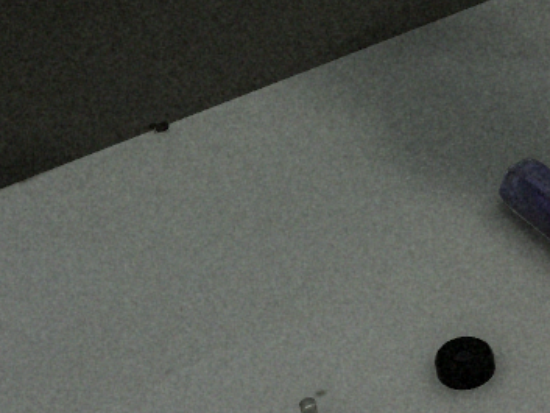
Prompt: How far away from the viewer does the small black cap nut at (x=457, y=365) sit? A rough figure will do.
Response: around 0.48 m

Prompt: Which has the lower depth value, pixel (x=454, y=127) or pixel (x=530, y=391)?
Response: pixel (x=530, y=391)

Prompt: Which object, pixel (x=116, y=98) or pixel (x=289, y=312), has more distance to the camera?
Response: pixel (x=116, y=98)

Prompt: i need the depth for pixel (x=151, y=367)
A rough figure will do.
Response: around 0.52 m

